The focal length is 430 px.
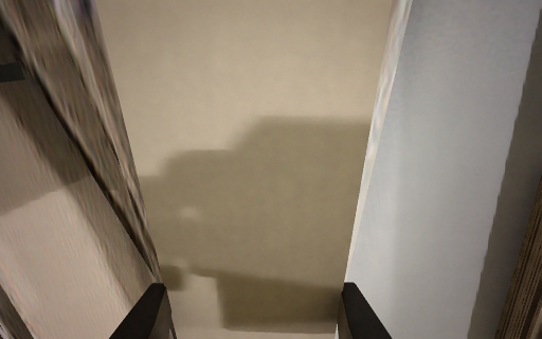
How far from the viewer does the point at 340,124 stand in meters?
0.078

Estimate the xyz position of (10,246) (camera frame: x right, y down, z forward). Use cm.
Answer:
(-9.2, 2.7, 15.0)

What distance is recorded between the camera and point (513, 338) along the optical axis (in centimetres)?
18.7

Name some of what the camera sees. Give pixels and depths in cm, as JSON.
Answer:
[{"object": "flat brown strips", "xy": [537, 289], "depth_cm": 16.2}]

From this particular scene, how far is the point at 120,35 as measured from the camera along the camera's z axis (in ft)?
0.227

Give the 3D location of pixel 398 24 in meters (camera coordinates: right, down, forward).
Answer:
(0.032, -0.037, 0.108)

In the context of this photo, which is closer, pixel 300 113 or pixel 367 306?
pixel 300 113

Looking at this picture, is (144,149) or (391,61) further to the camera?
(391,61)

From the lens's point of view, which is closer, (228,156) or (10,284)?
(228,156)

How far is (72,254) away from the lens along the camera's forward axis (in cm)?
16.2

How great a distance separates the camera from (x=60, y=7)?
0.338ft

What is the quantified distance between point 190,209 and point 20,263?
0.330 ft

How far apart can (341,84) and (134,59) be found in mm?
35

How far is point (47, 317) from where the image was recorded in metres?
0.174

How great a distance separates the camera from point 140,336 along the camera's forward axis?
0.312 ft

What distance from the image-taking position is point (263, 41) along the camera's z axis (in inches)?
2.71

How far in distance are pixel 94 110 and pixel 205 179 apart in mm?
53

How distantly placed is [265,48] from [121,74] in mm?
25
